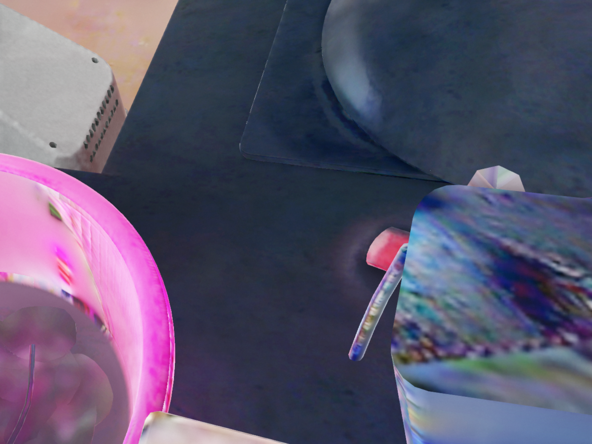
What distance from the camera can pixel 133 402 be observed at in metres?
0.57

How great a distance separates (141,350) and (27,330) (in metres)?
0.14

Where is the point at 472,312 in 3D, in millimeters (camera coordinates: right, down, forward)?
(48, 25, 241)

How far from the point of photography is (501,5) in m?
0.70

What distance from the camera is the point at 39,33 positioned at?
1.37 m

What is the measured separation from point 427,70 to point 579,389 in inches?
19.76

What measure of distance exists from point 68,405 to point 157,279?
0.401 feet

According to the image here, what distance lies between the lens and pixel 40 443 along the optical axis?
1.833 ft

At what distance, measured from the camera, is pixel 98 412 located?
57.8cm

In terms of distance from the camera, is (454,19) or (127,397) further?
(454,19)

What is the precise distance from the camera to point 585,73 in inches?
26.42

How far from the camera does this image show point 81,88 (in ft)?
4.48

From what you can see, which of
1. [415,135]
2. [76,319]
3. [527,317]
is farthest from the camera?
[415,135]

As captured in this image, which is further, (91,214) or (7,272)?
(7,272)

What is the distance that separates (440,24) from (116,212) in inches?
12.48

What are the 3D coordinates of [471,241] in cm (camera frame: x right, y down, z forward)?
(5.1, 0.6, 25.5)

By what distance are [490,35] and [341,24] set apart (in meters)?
0.14

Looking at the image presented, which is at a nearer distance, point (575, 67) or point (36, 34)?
point (575, 67)

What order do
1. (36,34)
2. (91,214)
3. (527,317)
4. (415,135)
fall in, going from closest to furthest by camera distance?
(527,317) < (91,214) < (415,135) < (36,34)

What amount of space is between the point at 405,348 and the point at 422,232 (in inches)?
1.51

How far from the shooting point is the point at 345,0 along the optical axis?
0.79 meters

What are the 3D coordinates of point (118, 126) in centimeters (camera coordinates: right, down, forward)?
(-29.0, -15.7, 144.2)

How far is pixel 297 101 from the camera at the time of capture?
2.448 feet
